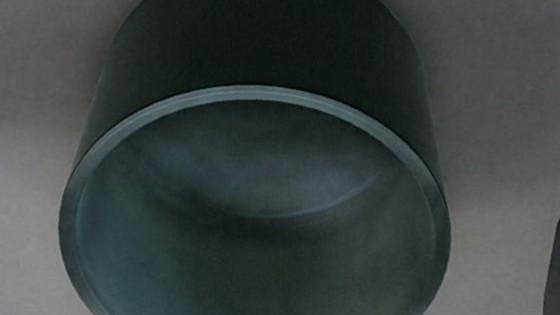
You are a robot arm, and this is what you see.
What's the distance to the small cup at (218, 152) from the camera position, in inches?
The camera is 7.5 inches from the small cup at (218, 152).
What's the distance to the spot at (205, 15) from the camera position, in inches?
The camera is 6.3 inches from the spot at (205, 15).
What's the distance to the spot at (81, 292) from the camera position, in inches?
The camera is 6.4 inches from the spot at (81, 292).
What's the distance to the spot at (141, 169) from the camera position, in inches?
The camera is 7.6 inches from the spot at (141, 169).
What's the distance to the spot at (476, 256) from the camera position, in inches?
The camera is 8.3 inches from the spot at (476, 256).
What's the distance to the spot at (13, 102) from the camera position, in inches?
The camera is 7.6 inches from the spot at (13, 102).
